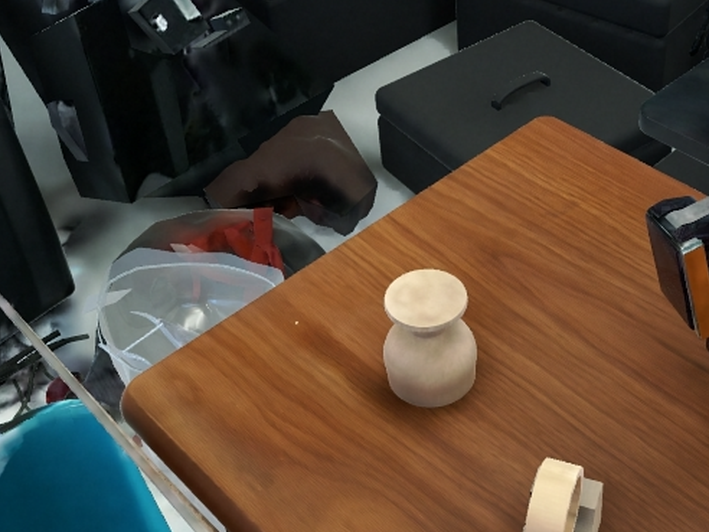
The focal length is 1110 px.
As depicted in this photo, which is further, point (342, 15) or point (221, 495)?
point (342, 15)

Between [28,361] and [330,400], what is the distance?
1116mm

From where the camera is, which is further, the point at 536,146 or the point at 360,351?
the point at 536,146

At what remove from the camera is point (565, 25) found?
1924 millimetres

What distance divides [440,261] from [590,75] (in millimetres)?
1213

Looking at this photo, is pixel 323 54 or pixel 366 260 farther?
pixel 323 54

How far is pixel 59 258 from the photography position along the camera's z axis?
167.3cm

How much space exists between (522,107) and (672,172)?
0.250 metres

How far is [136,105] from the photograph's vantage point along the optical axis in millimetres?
1548

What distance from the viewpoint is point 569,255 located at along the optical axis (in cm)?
64.1

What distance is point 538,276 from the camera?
2.073 feet

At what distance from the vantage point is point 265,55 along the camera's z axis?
1.801m

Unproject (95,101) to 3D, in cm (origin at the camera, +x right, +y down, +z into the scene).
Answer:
(-35.1, -22.3, 151.2)

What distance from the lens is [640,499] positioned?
0.517 meters

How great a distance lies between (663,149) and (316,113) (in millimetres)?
592

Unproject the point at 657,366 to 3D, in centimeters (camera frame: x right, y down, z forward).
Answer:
(15.7, 5.2, 57.4)

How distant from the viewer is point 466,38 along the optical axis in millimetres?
2111

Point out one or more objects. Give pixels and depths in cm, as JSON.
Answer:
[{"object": "pale wood ring", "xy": [561, 483], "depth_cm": 45.2}, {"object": "pale wooden vessel", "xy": [417, 346], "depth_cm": 55.4}]
